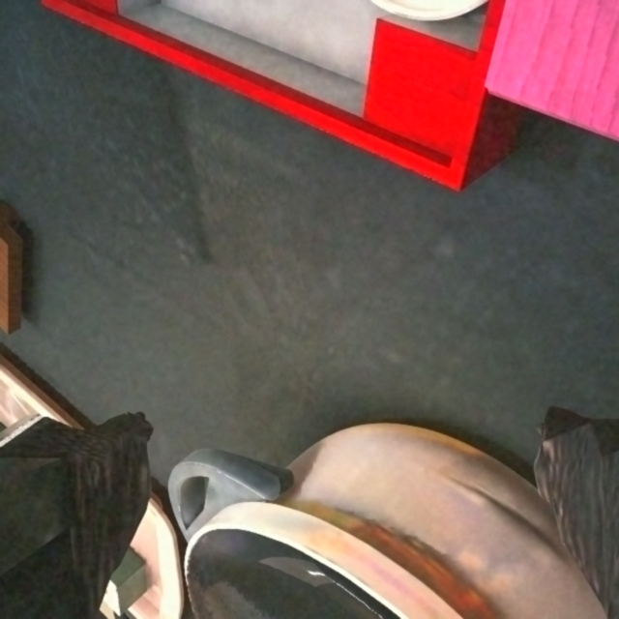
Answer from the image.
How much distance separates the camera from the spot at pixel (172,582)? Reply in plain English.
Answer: Around 35.5 cm.
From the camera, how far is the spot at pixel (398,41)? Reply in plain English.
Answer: Maybe 12.3 cm.
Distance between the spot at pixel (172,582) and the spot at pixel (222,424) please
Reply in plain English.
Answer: Best guess: 13.4 cm.
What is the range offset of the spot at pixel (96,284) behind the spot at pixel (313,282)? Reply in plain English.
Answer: Roughly 8.5 cm.
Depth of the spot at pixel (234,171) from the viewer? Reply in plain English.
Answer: 19.5 cm.
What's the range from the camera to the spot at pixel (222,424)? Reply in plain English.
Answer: Its depth is about 26.8 cm.
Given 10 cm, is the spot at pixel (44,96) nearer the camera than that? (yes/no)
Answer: no
